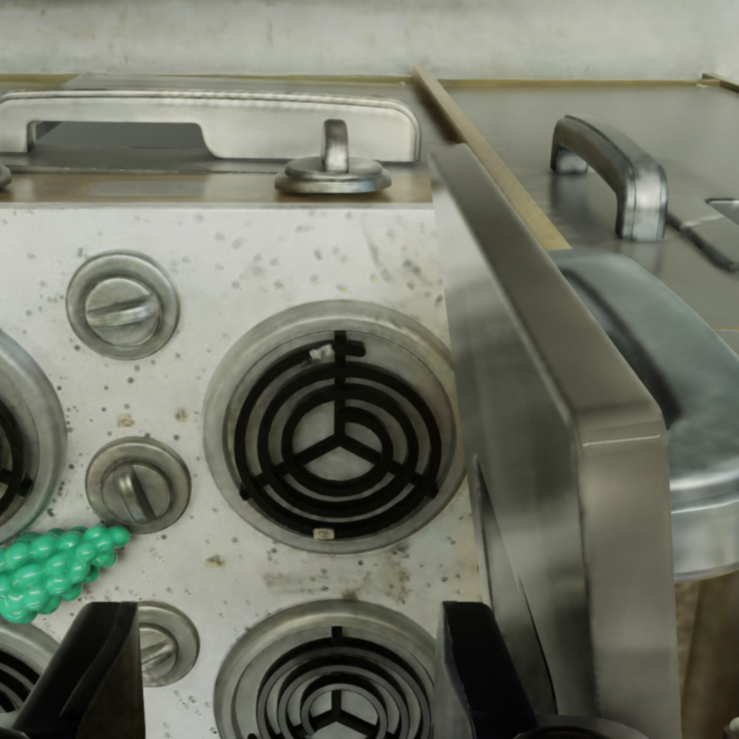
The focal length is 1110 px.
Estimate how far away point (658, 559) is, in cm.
11.0
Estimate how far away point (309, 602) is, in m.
0.589
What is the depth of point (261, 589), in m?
0.585
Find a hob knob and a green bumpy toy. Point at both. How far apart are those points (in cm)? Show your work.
Hob knob: pixel (115, 301), depth ≈ 51.0 cm
Green bumpy toy: pixel (28, 569), depth ≈ 54.1 cm
Difference across the image ≈ 13.7 cm
Depth difference = 54.1 - 51.0 = 3.1 cm
Total distance = √(difference across the image² + depth difference²) = √(13.7² + 3.1²) = 14.0 cm
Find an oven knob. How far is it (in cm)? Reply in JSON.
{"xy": [335, 166], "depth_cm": 52.9}
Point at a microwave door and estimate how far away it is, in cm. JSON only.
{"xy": [562, 451], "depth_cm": 11.4}
